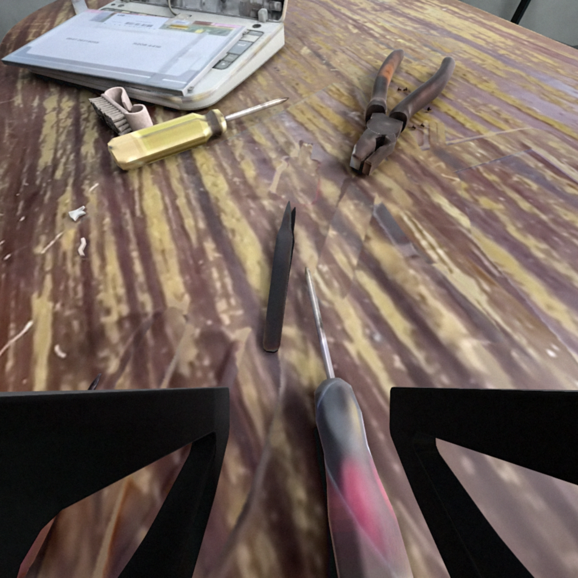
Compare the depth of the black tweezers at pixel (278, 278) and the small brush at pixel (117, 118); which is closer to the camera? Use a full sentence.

Between the small brush at pixel (117, 118) and the black tweezers at pixel (278, 278), the nearer to the camera turns out to be the black tweezers.

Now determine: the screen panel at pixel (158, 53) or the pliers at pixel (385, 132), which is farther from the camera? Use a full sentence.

Checking the screen panel at pixel (158, 53) against the pliers at pixel (385, 132), the farther from the camera turns out to be the screen panel.

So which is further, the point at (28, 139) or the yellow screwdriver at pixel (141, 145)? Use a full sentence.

Looking at the point at (28, 139) and the yellow screwdriver at pixel (141, 145), the one further back is the point at (28, 139).

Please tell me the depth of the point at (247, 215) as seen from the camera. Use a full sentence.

The picture puts the point at (247, 215) at a depth of 190 mm.

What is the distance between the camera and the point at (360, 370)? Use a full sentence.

The distance from the camera to the point at (360, 370) is 134 mm.

